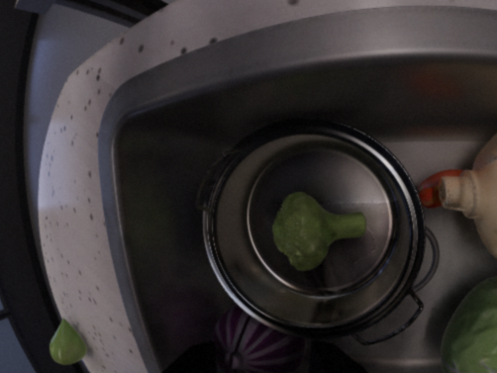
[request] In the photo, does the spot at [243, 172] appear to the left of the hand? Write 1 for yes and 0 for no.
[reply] 1
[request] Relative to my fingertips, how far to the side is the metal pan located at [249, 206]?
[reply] Left 0.7 cm.
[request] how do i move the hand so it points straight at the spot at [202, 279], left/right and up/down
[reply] Left 3.4 cm, then up 4.0 cm.
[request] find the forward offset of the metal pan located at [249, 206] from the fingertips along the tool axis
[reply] ~2.7 cm.
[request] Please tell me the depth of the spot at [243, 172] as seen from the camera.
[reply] ~12.3 cm.
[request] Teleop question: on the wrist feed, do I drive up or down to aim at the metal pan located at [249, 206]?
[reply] Up.
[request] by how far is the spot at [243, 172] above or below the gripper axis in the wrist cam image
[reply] Up 9.9 cm.
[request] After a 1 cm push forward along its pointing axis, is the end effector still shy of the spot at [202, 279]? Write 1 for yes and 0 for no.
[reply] 1
